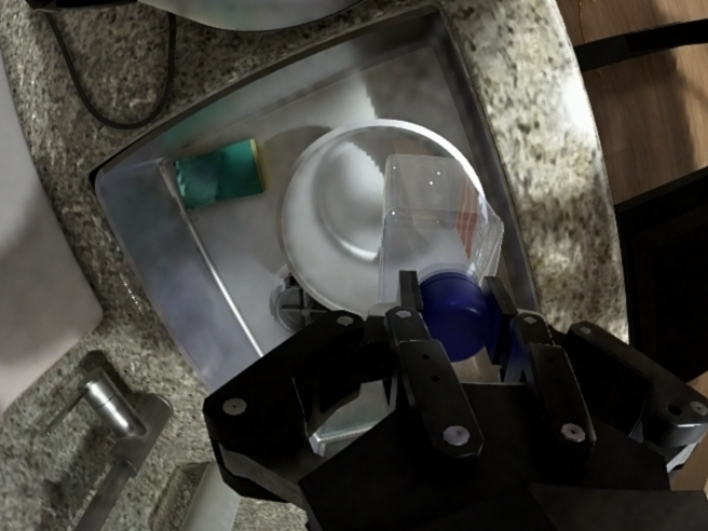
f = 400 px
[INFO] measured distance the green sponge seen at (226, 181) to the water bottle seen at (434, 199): 0.346 metres
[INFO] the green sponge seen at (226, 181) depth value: 0.472 metres
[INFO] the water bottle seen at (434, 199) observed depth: 0.198 metres
